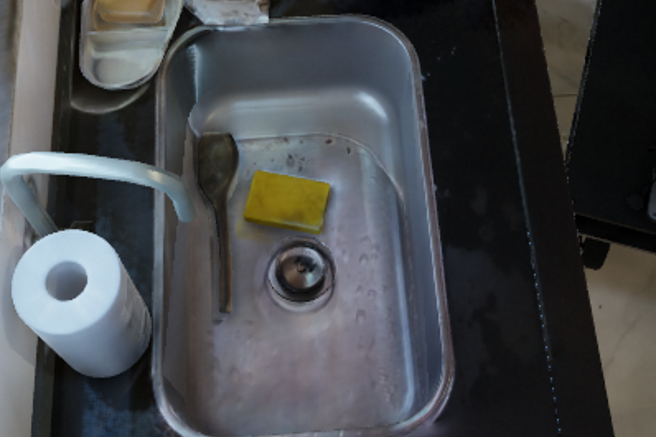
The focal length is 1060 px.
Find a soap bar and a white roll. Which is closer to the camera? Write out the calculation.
Soap bar: pixel (152, 12), depth ~ 140.9 cm
White roll: pixel (106, 327), depth ~ 106.9 cm
Depths: 106.9 < 140.9
Answer: white roll
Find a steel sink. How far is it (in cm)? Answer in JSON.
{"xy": [292, 84], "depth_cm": 157.2}
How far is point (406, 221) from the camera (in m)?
1.487
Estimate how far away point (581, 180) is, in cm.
187.5
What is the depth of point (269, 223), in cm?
148.2
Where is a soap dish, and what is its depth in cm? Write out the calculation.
Position in the image: (111, 53)
Endpoints: (80, 30), (172, 30)
Size in the image = 172 - 80 = 92 px
Real size ~ 12.0 cm
Depth = focal length * real size / size in the image = 1060 * 12.0 / 92 = 138.3 cm
